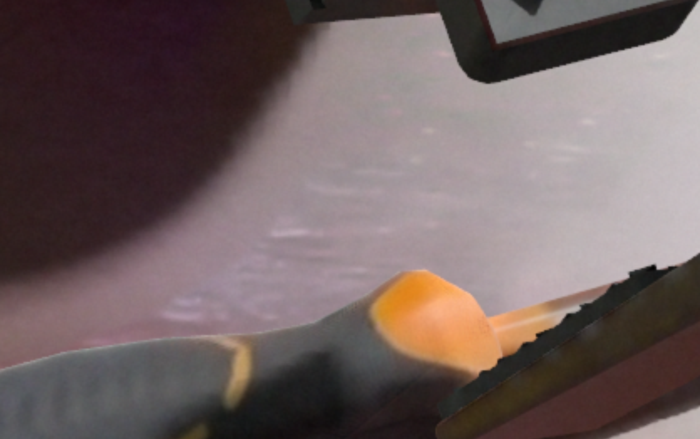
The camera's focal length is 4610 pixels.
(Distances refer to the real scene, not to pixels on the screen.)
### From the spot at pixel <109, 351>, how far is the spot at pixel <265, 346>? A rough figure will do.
roughly 0.02 m

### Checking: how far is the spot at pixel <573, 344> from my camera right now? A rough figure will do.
roughly 0.50 m

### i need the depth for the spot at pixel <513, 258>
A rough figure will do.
roughly 0.60 m

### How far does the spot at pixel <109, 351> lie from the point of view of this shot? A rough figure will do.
roughly 0.57 m

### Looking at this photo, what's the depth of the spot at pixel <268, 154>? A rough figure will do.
roughly 0.61 m

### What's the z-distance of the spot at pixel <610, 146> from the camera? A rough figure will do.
roughly 0.61 m

